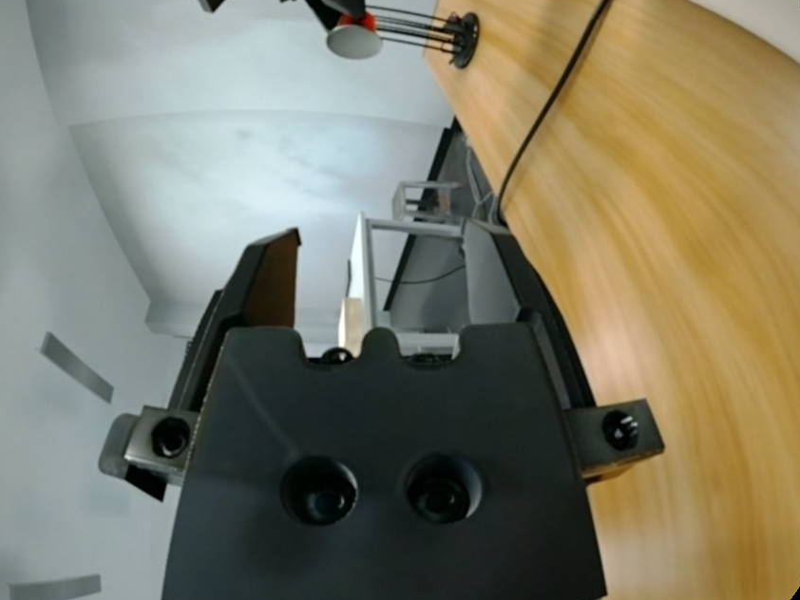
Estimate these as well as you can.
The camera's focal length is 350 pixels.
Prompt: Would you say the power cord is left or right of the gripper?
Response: Right.

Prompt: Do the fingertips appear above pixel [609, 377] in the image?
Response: Yes.

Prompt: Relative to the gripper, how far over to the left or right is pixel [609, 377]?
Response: Right 179 millimeters.

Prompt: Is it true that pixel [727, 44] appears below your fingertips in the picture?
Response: No.

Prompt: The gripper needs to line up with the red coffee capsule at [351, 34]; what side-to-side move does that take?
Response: Left 17 millimeters.

